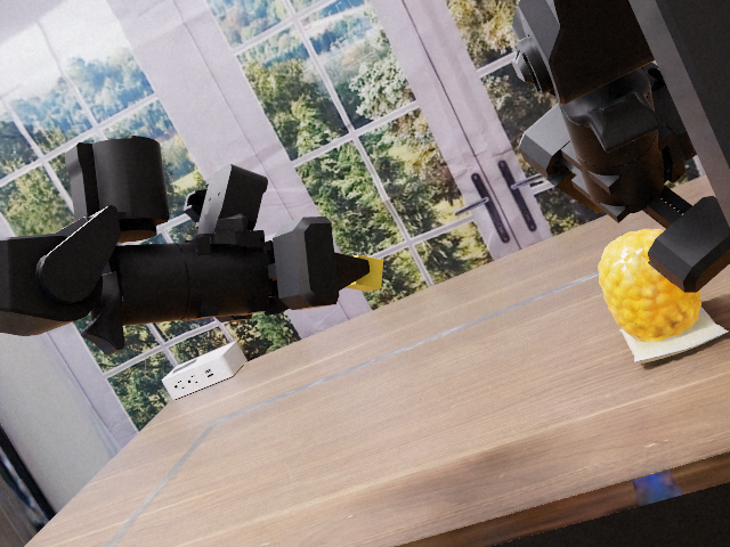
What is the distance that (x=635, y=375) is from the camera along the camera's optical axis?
72.1 cm

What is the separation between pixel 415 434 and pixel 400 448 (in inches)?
0.93

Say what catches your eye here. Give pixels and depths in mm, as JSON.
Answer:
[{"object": "yellow block", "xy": [364, 285], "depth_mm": 657}, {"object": "white box", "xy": [221, 366], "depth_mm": 1433}]

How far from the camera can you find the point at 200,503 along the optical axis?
3.094ft

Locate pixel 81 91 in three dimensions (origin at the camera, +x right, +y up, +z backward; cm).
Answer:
(-47.9, 30.8, -136.5)

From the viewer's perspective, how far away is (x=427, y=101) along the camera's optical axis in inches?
49.24

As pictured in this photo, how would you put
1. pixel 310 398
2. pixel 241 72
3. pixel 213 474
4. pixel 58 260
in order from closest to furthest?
pixel 58 260
pixel 213 474
pixel 310 398
pixel 241 72

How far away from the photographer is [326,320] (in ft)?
4.736

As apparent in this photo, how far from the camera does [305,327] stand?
4.793 feet

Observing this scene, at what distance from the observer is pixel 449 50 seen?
4.001ft

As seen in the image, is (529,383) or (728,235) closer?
(728,235)

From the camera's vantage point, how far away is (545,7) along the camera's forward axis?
0.432 m

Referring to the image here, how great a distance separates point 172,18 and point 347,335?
22.98 inches

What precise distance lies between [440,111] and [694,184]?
1.279ft

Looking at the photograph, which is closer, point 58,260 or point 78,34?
point 58,260

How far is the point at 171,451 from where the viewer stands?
1.191 m

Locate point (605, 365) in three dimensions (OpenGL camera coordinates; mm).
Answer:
(229, -88, -770)

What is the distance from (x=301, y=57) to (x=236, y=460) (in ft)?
2.087
